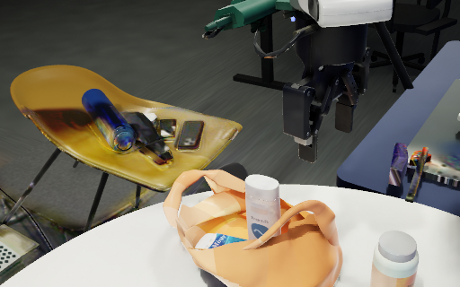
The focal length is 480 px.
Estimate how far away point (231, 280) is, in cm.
57.4
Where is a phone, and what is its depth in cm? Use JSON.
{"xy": [190, 135], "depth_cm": 157.0}
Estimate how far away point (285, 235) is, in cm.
57.6
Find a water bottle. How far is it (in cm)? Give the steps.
Location: (95, 108)
Endpoints: (97, 127), (119, 112)
Size in pixels = sqrt((119 - 97)^2 + (127 - 112)^2) = 27 px
Actual size: about 8.5 cm
Distance = focal length * actual size / size in pixels = 480 * 8.5 / 27 = 151.1 cm
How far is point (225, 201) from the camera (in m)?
0.750
